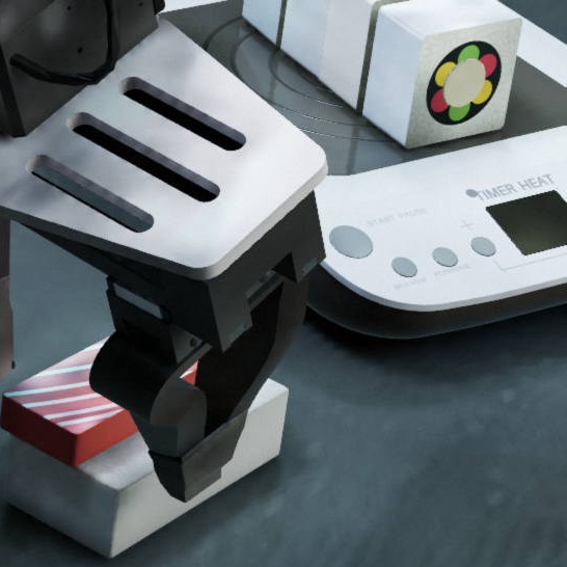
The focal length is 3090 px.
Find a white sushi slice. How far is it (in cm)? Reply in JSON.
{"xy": [306, 53], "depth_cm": 95.0}
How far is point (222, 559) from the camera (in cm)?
78.6
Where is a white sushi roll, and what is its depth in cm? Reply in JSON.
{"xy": [432, 51], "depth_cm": 90.1}
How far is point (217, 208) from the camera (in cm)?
66.4
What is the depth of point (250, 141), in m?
0.68
